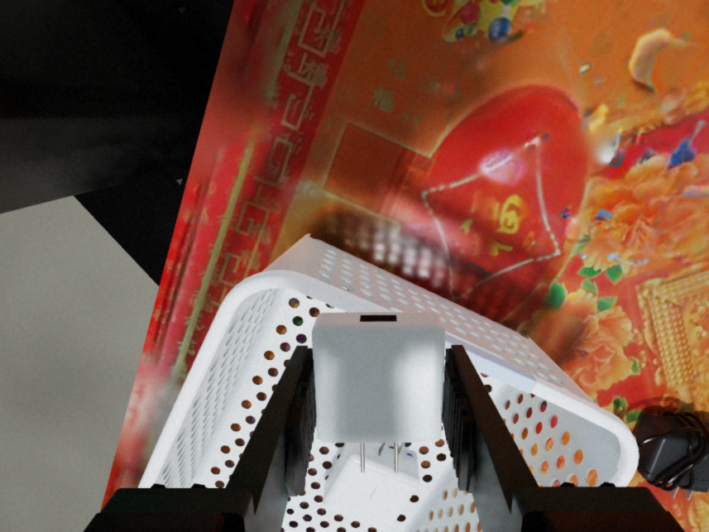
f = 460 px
Compute the depth of the spot at (x=453, y=449) in camera coordinates. Answer in m. Tell me briefly.

0.135 metres or so.

What's the distance to the white charger at (x=393, y=395) from the camera position in m? Answer in a sentence.

It's roughly 0.155 metres from the lens.

quick check: the spot at (x=173, y=430) or the black charger at (x=707, y=452) closer to cam? Tell me briefly.

The spot at (x=173, y=430), by the look of it.

